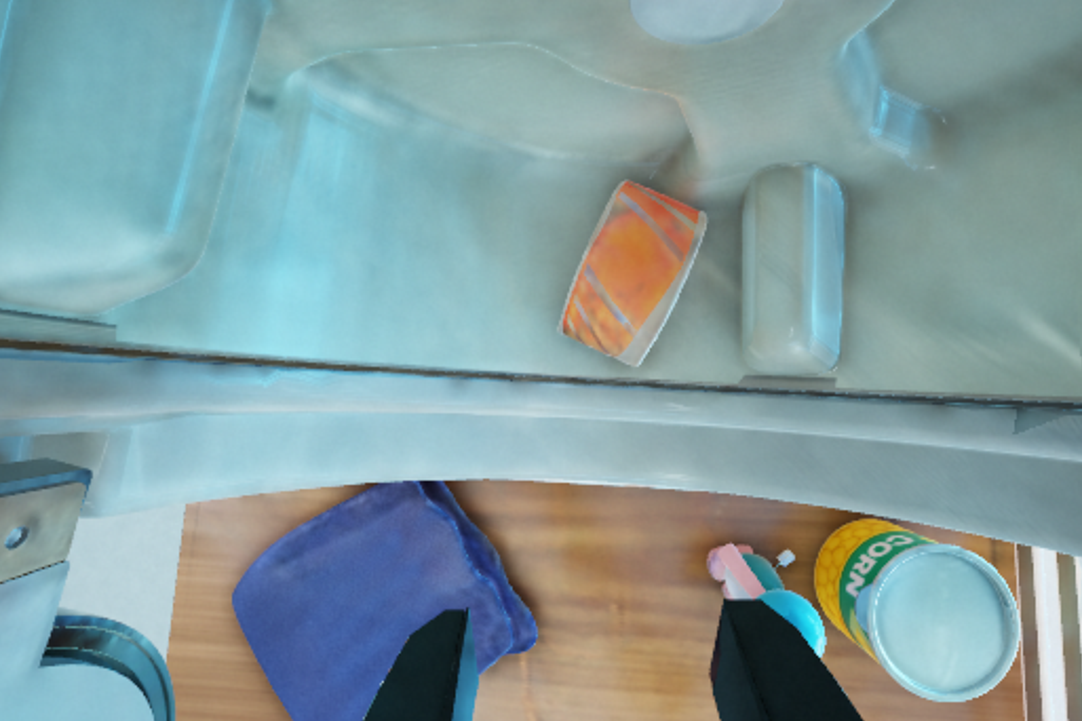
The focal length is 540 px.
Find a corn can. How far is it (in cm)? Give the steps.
Position in the image: (962, 652)
Edges: (890, 675), (995, 570)
Apparent size = √((995 - 890)² + (675 - 570)²) = 148 px
Physical size ≈ 6.6 cm
Distance = focal length × physical size / apparent size = 540 × 6.6 / 148 = 24.1 cm
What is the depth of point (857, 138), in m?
0.154
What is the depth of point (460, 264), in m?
0.195
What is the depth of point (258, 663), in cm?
29.2
